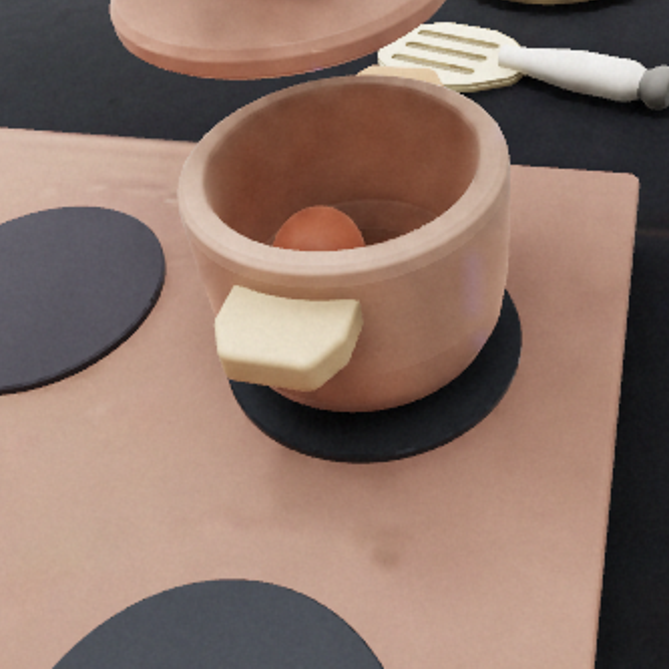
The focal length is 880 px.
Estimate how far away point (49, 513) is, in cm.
26.2
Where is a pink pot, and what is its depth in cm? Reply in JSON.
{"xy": [264, 306], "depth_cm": 22.8}
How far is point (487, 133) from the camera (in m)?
0.26
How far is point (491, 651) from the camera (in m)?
0.22
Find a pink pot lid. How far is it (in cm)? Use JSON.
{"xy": [290, 21], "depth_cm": 22.3}
